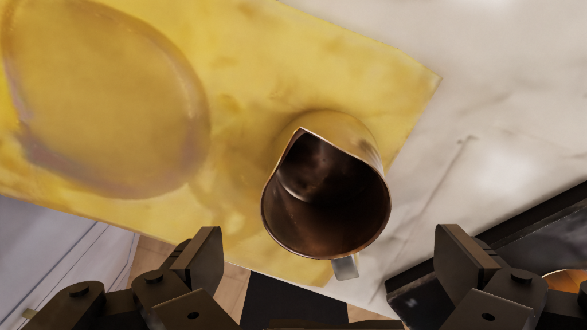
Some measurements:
The 3D distance between point 391,226 and the pitcher at 312,163 comes to 0.086 m.
Point 398,7 appears at a camera distance of 0.217 m.
Point 58,275 sits 0.682 m from the camera.
The camera depth at the pitcher at 312,163 is 0.257 m.
From where the picture was taken, point 232,238 is about 0.294 m away.
